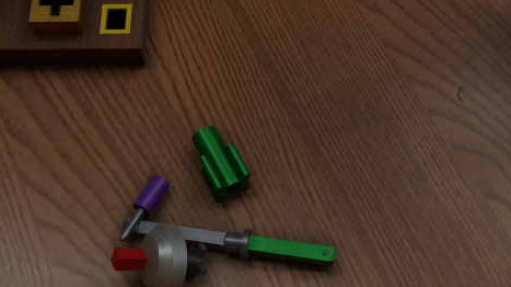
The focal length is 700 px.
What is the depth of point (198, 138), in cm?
47.1
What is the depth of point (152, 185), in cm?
46.5
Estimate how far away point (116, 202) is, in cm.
47.7
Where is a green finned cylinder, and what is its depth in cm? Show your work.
Location: (227, 171)
Endpoints: (202, 129), (236, 192)
Size in the image = √((236 − 202)² + (192 − 129)²) = 72 px
Actual size ≈ 4.8 cm
Depth = focal length × actual size / size in the image = 700 × 4.8 / 72 = 46.7 cm
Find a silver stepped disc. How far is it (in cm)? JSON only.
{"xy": [163, 278], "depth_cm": 41.7}
